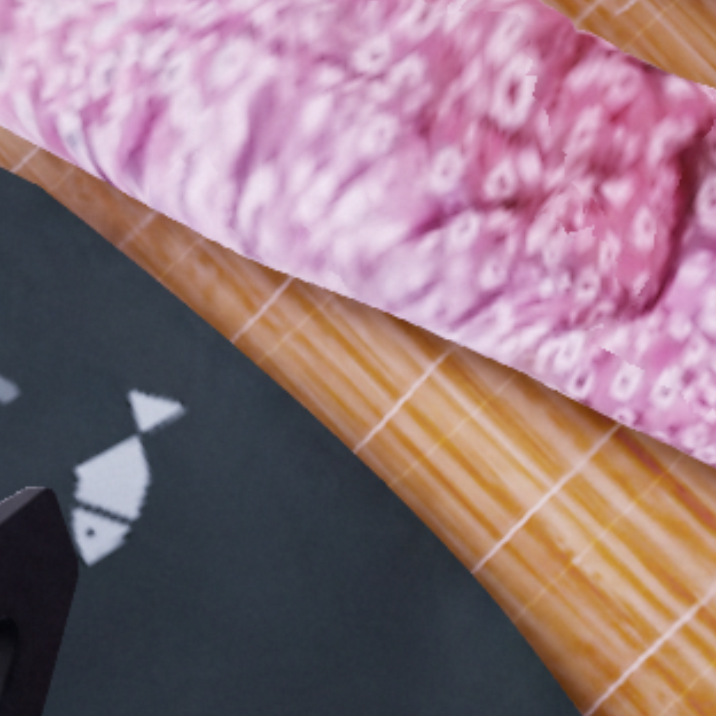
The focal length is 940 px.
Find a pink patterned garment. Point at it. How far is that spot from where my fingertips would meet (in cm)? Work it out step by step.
Where the fingertips would meet: pixel (483, 534), depth ≈ 11.2 cm
Pink patterned garment: pixel (701, 235), depth ≈ 30.8 cm
Forward = object depth − fingertip depth = 30.8 − 11.2 = 19.6 cm
Right of the fingertips ≈ 7.1 cm
Down from the fingertips ≈ -6.7 cm
Total distance = √(forward² + right² + down²) = √(19.6² + 7.1² + (-6.7)²) = 21.9 cm
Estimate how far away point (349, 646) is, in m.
0.309
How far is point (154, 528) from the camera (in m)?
0.315
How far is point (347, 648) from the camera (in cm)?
30.9
